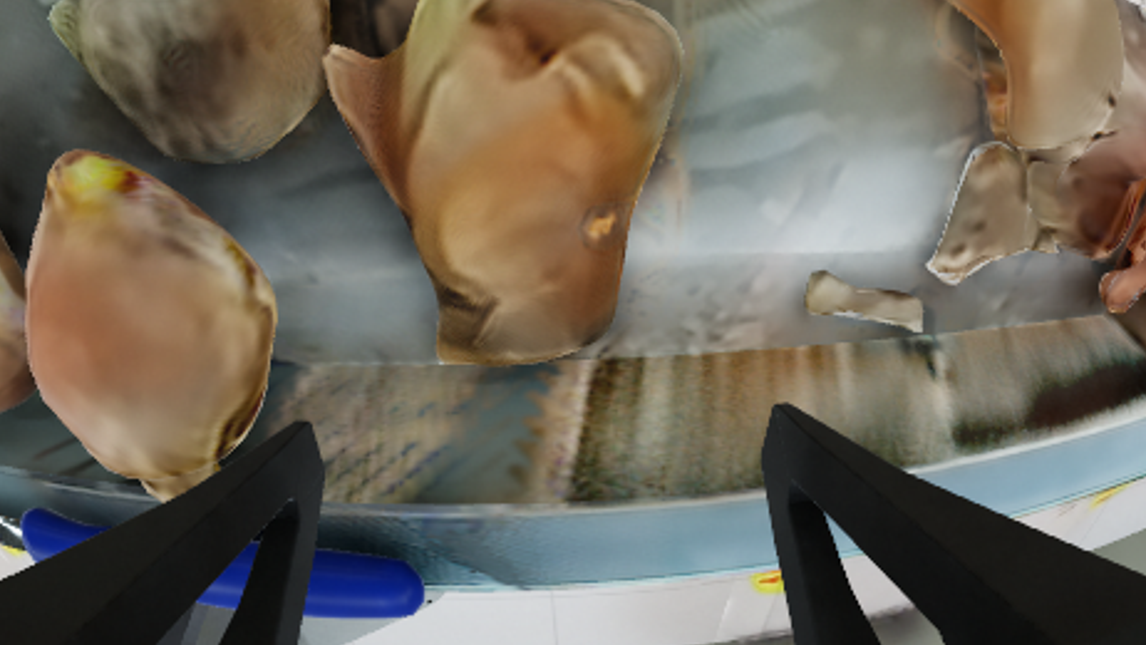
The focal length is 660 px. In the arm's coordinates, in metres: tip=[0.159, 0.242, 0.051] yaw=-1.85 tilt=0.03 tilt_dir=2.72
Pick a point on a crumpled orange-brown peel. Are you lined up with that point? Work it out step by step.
Crumpled orange-brown peel: pixel (507, 110)
Going straight down, the gripper lands at: (539, 233)
Offset right in the picture ~ -0.006 m
Offset up in the picture ~ 0.044 m
Picture right, in the arm's axes = (cos(yaw), sin(yaw)) = (cos(-1.85), sin(-1.85)) = (-0.276, -0.961)
Picture up, in the arm's axes = (-sin(yaw), cos(yaw)) = (0.961, -0.276)
Move = offset right * picture right + offset up * picture up = -0.006 * (-0.276, -0.961) + 0.044 * (0.961, -0.276) = (0.044, -0.006) m
New position = tip + move = (0.159, 0.242) + (0.044, -0.006) = (0.203, 0.236) m
Distance to move = sqrt(0.044**2 + (-0.006)**2) = 0.044 m
Lined up (within 0.02 m)? 0.044 >= 0.02, so no
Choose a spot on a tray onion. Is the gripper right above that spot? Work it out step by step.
Tray onion: pixel (135, 358)
Going straight down, the gripper lands at: (539, 233)
Offset right in the picture ~ -0.099 m
Offset up in the picture ~ -0.002 m
Picture right, in the arm's axes = (cos(yaw), sin(yaw)) = (cos(-1.85), sin(-1.85)) = (-0.276, -0.961)
Picture up, in the arm's axes = (-sin(yaw), cos(yaw)) = (0.961, -0.276)
Move = offset right * picture right + offset up * picture up = -0.099 * (-0.276, -0.961) + (-0.002) * (0.961, -0.276) = (0.025, 0.096) m
New position = tip + move = (0.159, 0.242) + (0.025, 0.096) = (0.184, 0.338) m
Distance to move = sqrt(0.025**2 + 0.096**2) = 0.099 m
Lined up (within 0.02 m)? 0.099 >= 0.02, so no
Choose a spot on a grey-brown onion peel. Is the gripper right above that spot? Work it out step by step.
Grey-brown onion peel: pixel (179, 50)
Going straight down, the gripper lands at: (539, 233)
Offset right in the picture ~ -0.095 m
Offset up in the picture ~ 0.060 m
Picture right, in the arm's axes = (cos(yaw), sin(yaw)) = (cos(-1.85), sin(-1.85)) = (-0.276, -0.961)
Picture up, in the arm's axes = (-sin(yaw), cos(yaw)) = (0.961, -0.276)
Move = offset right * picture right + offset up * picture up = -0.095 * (-0.276, -0.961) + 0.060 * (0.961, -0.276) = (0.084, 0.075) m
New position = tip + move = (0.159, 0.242) + (0.084, 0.075) = (0.243, 0.317) m
Distance to move = sqrt(0.084**2 + 0.075**2) = 0.113 m
Lined up (within 0.02 m)? 0.113 >= 0.02, so no
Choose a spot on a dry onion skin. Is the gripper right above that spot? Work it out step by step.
Dry onion skin: pixel (1072, 8)
Going straight down, the gripper lands at: (539, 233)
Offset right in the picture ~ 0.147 m
Offset up in the picture ~ 0.078 m
Picture right, in the arm's axes = (cos(yaw), sin(yaw)) = (cos(-1.85), sin(-1.85)) = (-0.276, -0.961)
Picture up, in the arm's axes = (-sin(yaw), cos(yaw)) = (0.961, -0.276)
Move = offset right * picture right + offset up * picture up = 0.147 * (-0.276, -0.961) + 0.078 * (0.961, -0.276) = (0.034, -0.163) m
New position = tip + move = (0.159, 0.242) + (0.034, -0.163) = (0.193, 0.079) m
Distance to move = sqrt(0.034**2 + (-0.163)**2) = 0.167 m
Lined up (within 0.02 m)? 0.167 >= 0.02, so no
